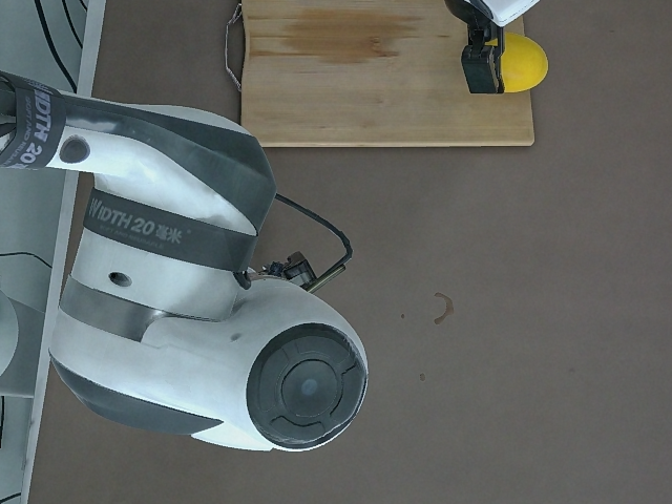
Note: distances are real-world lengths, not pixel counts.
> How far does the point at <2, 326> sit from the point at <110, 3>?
My estimate is 38.9 centimeters.
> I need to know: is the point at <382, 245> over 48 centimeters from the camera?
yes
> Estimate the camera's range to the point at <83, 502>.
Maybe 71.0 centimeters.
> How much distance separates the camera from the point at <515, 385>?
Close to 76.0 centimeters.
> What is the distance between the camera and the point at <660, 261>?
Around 80.2 centimeters.
